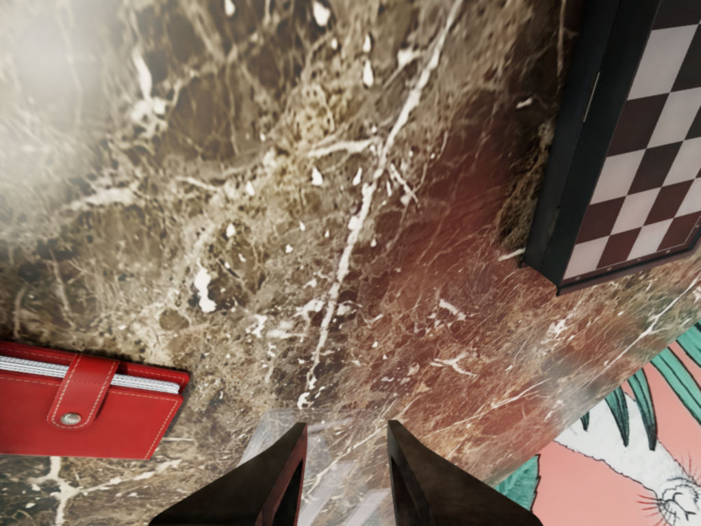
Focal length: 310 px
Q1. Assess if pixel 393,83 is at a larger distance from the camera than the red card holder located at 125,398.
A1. No

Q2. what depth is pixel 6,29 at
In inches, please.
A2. Estimated at 4.3 inches.

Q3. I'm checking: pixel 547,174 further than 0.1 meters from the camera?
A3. Yes

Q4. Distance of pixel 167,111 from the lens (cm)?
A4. 13.4 centimeters.

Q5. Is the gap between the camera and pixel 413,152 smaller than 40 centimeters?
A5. Yes

